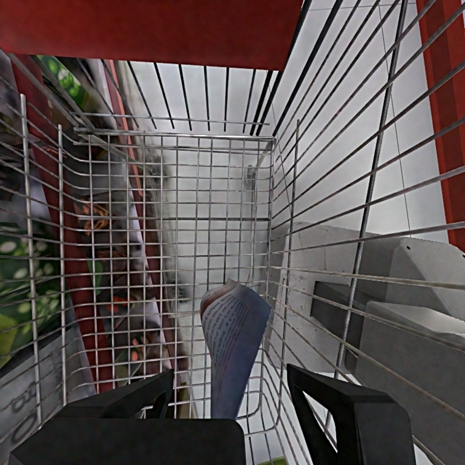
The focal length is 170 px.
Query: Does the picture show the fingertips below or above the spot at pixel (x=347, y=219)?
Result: below
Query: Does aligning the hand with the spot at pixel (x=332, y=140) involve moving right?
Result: yep
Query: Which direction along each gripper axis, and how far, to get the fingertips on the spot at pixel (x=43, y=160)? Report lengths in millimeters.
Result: 299 mm to the left / 241 mm up / 106 mm forward
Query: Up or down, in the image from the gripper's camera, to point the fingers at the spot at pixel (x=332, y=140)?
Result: up
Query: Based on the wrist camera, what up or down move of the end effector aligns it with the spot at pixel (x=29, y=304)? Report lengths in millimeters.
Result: 27 mm up
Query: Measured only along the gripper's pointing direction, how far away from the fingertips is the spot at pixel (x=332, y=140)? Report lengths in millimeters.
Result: around 9 mm
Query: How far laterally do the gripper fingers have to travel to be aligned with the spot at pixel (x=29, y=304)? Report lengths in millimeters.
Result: 268 mm to the left
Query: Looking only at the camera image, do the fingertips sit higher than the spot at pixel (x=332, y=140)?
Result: nope
